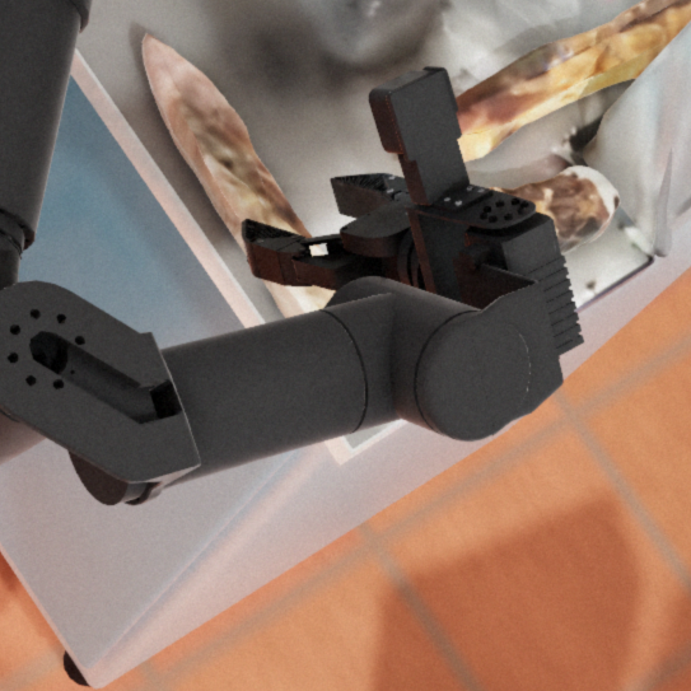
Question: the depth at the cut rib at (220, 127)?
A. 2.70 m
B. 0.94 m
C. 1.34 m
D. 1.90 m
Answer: D

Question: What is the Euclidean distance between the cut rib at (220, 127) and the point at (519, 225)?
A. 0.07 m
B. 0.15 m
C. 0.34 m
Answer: C

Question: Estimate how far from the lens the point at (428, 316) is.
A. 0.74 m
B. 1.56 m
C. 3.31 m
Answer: B

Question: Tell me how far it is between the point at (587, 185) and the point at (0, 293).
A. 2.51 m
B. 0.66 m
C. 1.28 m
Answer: B

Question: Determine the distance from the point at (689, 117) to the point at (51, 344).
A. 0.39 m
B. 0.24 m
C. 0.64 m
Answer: C

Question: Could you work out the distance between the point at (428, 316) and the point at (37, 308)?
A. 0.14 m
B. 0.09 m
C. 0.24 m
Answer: C

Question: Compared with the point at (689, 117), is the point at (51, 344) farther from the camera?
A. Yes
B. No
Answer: B

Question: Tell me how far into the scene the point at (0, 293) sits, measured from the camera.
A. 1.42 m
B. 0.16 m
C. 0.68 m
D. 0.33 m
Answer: A

